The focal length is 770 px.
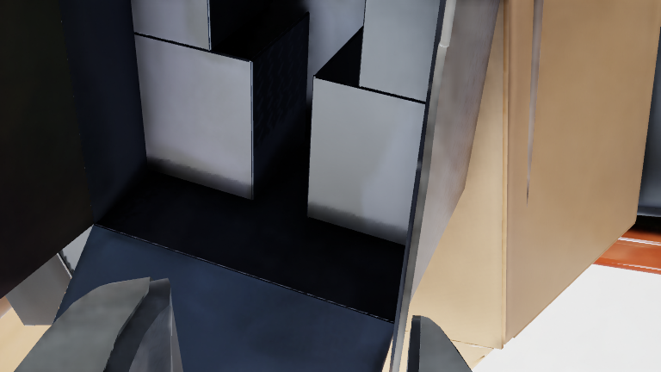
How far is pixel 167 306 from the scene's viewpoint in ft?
0.315

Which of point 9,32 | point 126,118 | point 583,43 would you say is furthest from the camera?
point 583,43

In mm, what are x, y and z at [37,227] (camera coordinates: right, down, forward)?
(-77, 11, 202)

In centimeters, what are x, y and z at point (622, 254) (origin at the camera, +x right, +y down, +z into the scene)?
(13.9, 3.3, 36.6)

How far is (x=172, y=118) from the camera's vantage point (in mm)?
229

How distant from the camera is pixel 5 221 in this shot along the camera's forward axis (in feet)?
0.623

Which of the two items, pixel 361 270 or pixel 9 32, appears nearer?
pixel 9 32

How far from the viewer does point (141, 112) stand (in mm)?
233

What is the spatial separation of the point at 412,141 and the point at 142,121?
86 millimetres

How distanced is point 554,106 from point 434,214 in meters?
0.075

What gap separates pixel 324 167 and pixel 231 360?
0.192 ft

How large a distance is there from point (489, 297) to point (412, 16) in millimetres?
129

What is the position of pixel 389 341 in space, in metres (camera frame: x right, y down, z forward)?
(0.015, 0.040, 0.197)

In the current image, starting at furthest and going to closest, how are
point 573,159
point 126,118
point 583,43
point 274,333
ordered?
point 573,159, point 583,43, point 126,118, point 274,333

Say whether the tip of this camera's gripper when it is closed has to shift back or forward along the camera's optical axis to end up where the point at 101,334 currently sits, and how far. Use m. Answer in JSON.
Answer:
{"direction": "back", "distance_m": 0.039}

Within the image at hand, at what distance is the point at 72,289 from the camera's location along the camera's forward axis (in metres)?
0.220

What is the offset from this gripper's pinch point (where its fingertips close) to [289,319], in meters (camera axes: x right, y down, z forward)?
(-0.006, 0.013, 0.073)

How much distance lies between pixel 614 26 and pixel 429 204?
0.120m

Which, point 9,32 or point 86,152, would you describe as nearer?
point 9,32

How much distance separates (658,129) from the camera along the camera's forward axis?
0.322 m

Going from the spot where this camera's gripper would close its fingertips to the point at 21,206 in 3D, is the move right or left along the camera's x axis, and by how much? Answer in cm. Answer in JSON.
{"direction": "left", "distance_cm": 7.3}

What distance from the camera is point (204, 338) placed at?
20.8 centimetres

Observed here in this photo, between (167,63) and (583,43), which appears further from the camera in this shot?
(583,43)

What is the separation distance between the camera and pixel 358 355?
198 millimetres

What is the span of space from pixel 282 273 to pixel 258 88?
0.171 ft

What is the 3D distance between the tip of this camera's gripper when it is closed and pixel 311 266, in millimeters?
83

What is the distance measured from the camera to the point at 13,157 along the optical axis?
186 mm
